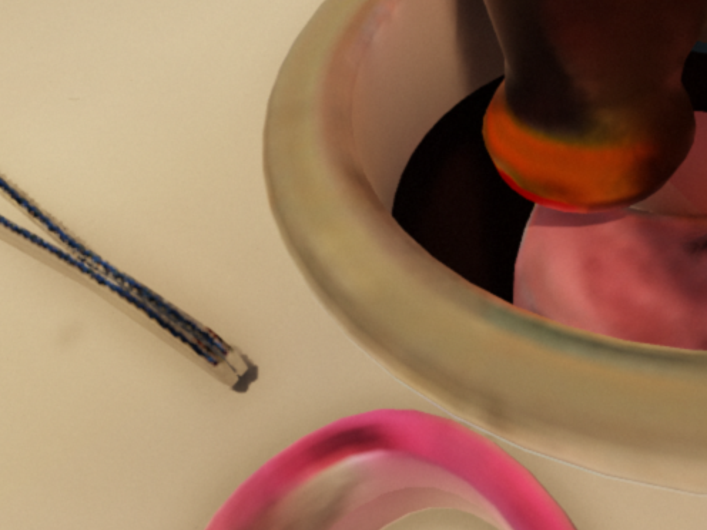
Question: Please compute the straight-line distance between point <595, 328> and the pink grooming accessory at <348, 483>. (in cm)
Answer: Estimated: 5.4 centimetres.

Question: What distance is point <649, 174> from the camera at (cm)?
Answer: Its depth is about 7.5 centimetres.

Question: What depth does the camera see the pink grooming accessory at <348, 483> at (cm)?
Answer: That's 3.1 centimetres.

